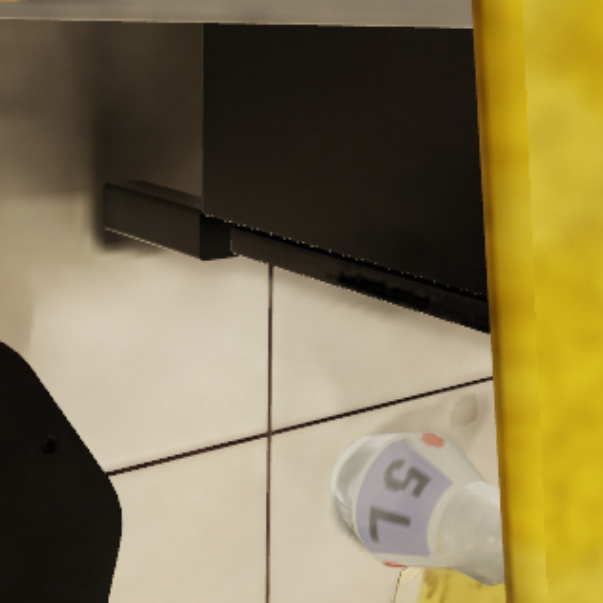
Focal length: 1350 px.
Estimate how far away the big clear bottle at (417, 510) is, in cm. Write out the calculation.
Actual size ≈ 14.5 cm
Edges: (417, 431), (417, 566)
Size in the image = 566 - 431 = 135 px
Distance from the camera = focal length * actual size / size in the image = 1350 * 14.5 / 135 = 145.0 cm
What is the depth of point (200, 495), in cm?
140.3
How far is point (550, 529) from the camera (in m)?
0.124
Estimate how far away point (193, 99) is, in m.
1.281
